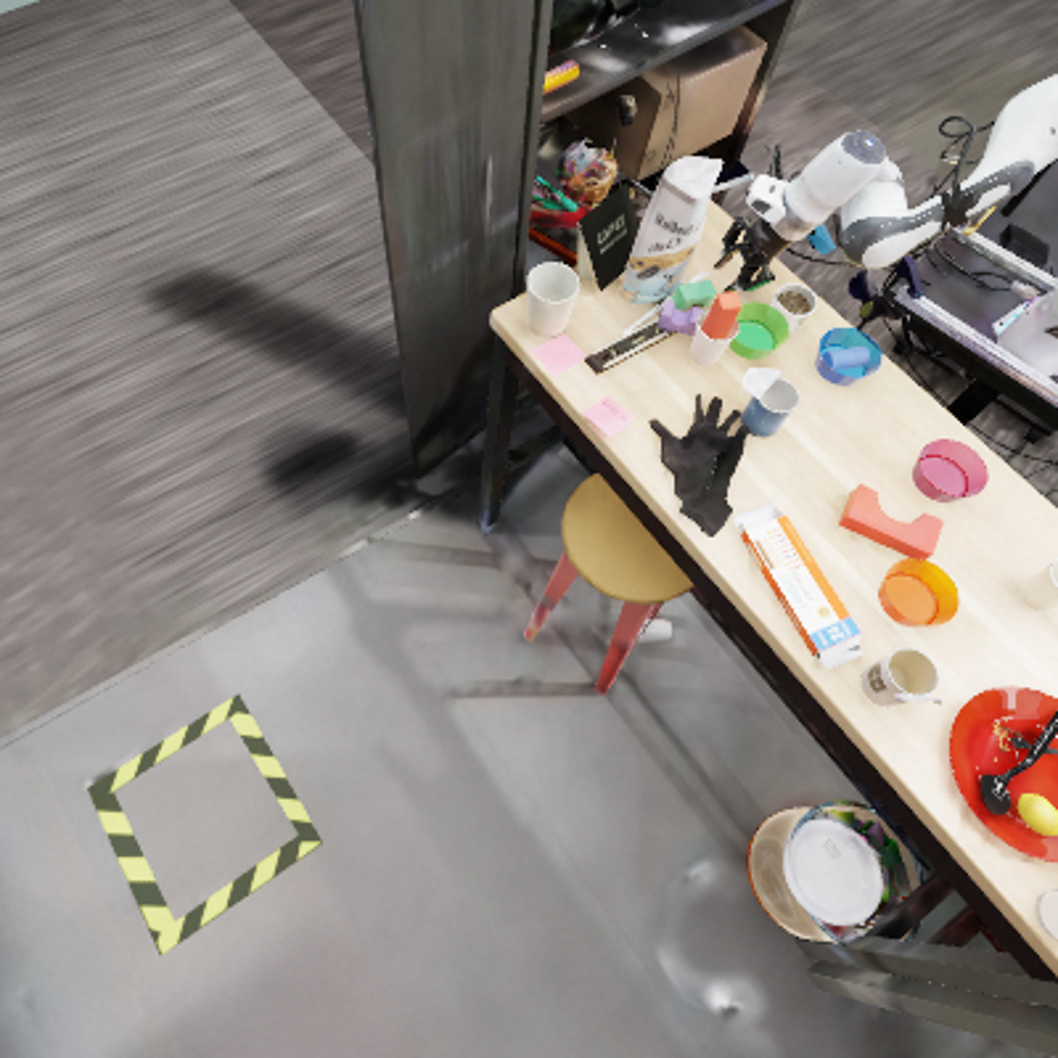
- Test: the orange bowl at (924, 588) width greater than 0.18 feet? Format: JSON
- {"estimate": true}
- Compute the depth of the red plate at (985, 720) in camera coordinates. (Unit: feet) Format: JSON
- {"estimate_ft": 4.0}
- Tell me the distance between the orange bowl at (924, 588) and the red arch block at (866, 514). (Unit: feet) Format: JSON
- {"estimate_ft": 0.5}
